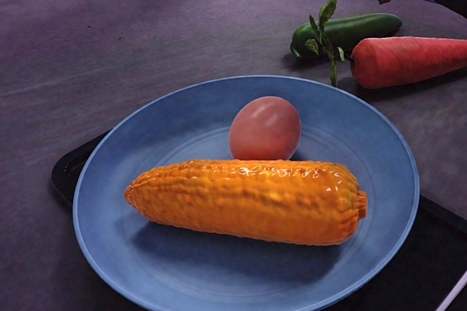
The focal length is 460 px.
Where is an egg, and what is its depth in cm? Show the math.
Position in the image: (258, 137)
Opposite edges: (230, 128), (301, 128)
Size in pixels = 301 − 230 = 71 px
Real size ≈ 4.5 cm
Depth = focal length × real size ÷ size in pixels = 460 × 4.5 ÷ 71 = 29.2 cm
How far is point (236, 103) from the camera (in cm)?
35.0
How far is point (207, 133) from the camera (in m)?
0.34
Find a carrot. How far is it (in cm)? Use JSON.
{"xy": [391, 61], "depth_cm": 36.1}
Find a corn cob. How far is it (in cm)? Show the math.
Position in the image: (244, 198)
Opposite edges: (123, 192), (366, 206)
Size in pixels = √((366 − 123)² + (206 − 192)²) = 243 px
Real size ≈ 13.3 cm
Depth = focal length × real size ÷ size in pixels = 460 × 13.3 ÷ 243 = 25.2 cm
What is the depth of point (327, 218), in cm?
22.2
